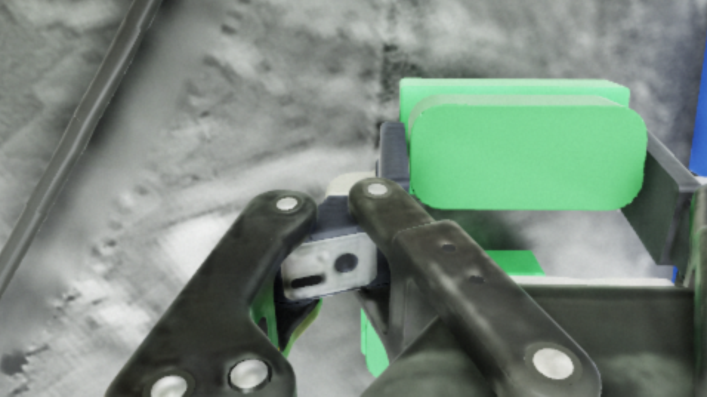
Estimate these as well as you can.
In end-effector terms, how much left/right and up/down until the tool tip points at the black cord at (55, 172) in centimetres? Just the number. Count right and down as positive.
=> (-14.6, 1.8)
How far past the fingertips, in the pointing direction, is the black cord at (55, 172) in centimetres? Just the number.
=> 1.4
